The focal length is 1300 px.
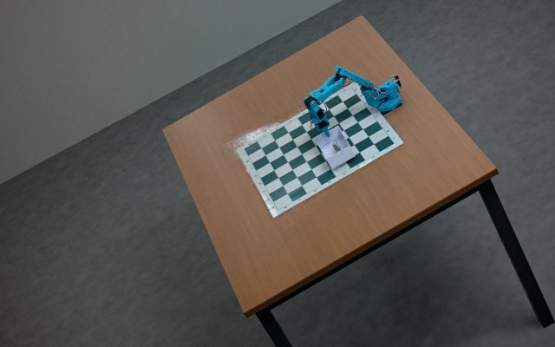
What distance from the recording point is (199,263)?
18.594 ft

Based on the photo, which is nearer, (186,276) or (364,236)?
(364,236)

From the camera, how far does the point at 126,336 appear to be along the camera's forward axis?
5.50m

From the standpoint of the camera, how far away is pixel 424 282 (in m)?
4.95

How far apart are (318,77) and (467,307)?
1033mm

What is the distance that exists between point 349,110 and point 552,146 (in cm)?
102.0

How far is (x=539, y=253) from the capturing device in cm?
479.4

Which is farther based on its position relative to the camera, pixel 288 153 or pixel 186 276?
pixel 186 276

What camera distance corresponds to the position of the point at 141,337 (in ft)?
17.88

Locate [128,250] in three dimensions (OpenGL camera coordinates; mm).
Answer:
(-687, -354, -5984)

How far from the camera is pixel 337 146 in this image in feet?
14.53

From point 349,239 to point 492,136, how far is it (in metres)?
1.53

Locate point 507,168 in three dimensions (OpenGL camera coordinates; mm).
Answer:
(932, 19, -5245)

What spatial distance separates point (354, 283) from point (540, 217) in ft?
2.53

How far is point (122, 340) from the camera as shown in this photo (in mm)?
5490

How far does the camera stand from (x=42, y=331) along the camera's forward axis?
5.79 meters

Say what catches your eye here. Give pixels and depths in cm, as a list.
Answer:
- white box (339,156): 441.3 cm

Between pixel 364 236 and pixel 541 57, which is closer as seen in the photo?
pixel 364 236
